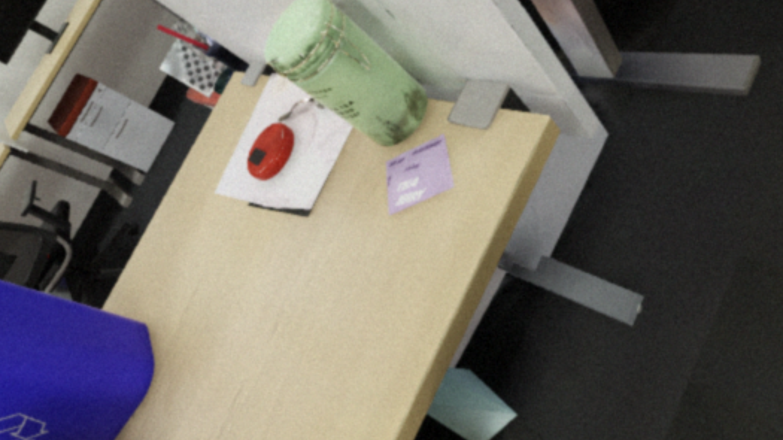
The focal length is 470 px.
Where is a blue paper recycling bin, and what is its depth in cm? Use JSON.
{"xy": [78, 381], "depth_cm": 61.2}
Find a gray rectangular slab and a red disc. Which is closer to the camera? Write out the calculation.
Gray rectangular slab: pixel (486, 105), depth ≈ 48.4 cm
Red disc: pixel (260, 157), depth ≈ 70.5 cm
Compare the depths: 48.4 < 70.5
Closer to the camera: gray rectangular slab
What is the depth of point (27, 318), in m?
0.61
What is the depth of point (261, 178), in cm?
69.7
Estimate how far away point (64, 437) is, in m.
0.64
